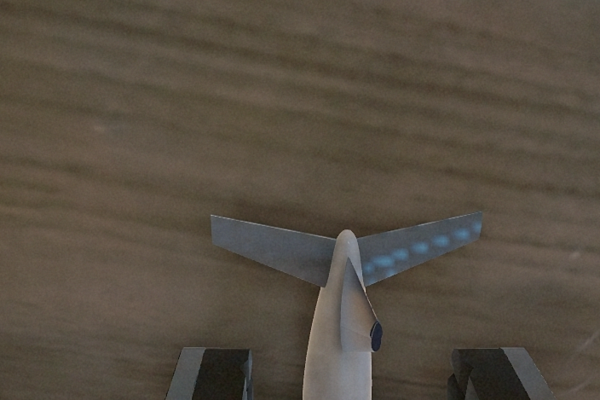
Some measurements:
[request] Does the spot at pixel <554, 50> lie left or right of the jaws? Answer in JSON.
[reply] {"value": "right"}
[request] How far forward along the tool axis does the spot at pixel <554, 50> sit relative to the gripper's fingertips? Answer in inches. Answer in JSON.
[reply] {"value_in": 0.7}
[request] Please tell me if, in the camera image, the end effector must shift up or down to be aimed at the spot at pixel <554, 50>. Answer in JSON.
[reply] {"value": "up"}
